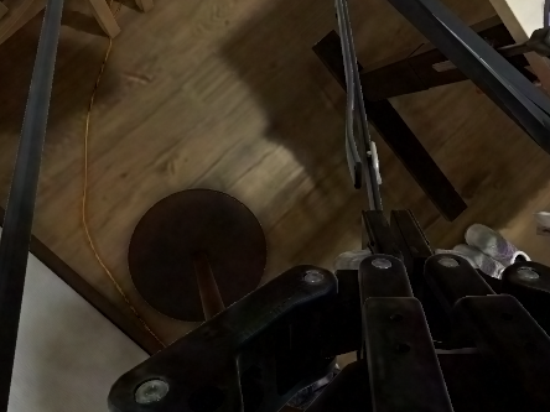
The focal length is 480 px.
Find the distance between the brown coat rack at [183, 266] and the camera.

1.4m

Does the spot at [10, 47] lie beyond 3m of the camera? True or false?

false

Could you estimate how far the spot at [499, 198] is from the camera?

1.6m

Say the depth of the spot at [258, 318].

0.1m

